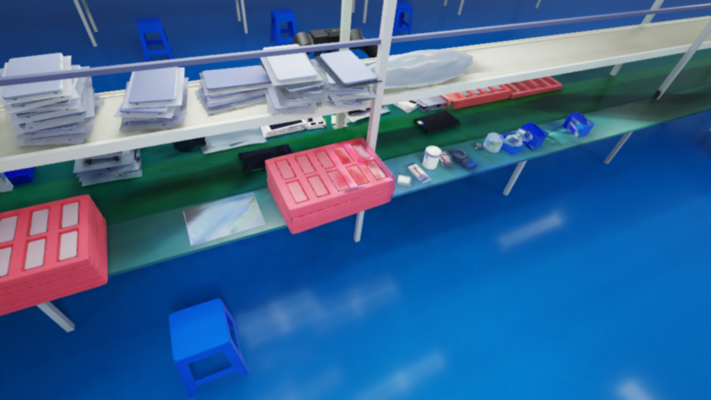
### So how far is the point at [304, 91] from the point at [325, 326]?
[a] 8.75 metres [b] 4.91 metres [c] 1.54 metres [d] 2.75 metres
[c] 1.54 metres

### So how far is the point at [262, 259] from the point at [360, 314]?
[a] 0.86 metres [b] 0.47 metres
[a] 0.86 metres

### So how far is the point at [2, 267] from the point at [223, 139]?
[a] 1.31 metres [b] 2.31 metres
[a] 1.31 metres

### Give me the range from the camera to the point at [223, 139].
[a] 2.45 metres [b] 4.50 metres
[a] 2.45 metres

